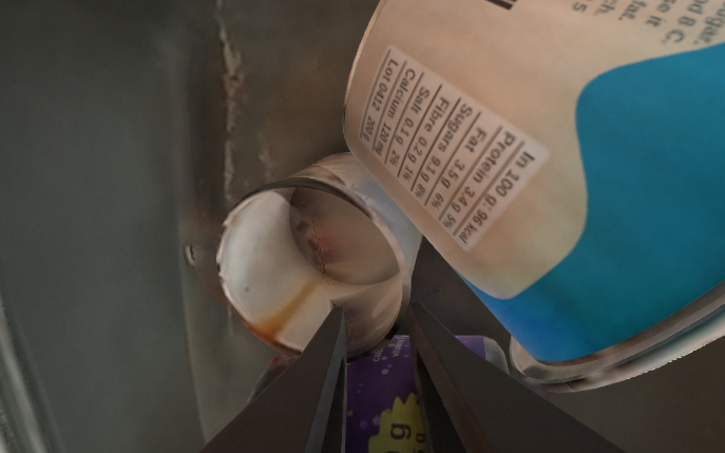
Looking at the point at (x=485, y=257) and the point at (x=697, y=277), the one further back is the point at (x=485, y=257).
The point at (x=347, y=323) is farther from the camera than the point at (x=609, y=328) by 8.2 cm.
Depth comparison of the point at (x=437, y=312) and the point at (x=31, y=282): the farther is the point at (x=437, y=312).
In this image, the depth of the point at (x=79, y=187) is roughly 12.8 cm.
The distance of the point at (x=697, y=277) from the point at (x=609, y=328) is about 1.5 cm.
